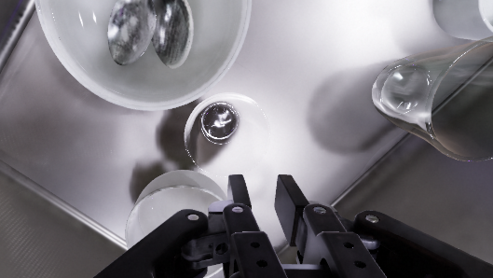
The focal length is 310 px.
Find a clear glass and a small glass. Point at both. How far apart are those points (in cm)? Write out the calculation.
Clear glass: at (426, 101), depth: about 21.9 cm
Small glass: at (222, 122), depth: about 32.6 cm
Offset across the image: about 13.8 cm
Depth offset = 32.6 - 21.9 = 10.7 cm
Straight-line distance = sqrt(offset across the image^2 + depth offset^2) = sqrt(13.8^2 + 10.7^2) = 17.5 cm
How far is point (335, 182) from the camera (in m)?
0.361
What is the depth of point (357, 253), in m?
0.093
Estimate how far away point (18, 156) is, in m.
0.344
